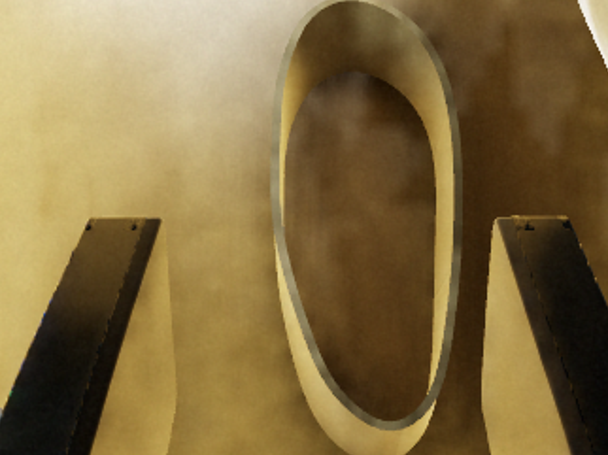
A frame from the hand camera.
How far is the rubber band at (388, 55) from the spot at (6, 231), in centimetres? 5.5
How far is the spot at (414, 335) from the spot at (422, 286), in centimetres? 0.6
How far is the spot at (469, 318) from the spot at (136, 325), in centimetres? 6.3
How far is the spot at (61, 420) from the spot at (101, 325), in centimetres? 1.2
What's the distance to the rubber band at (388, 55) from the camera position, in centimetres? 14.5
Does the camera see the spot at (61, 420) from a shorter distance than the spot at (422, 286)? yes
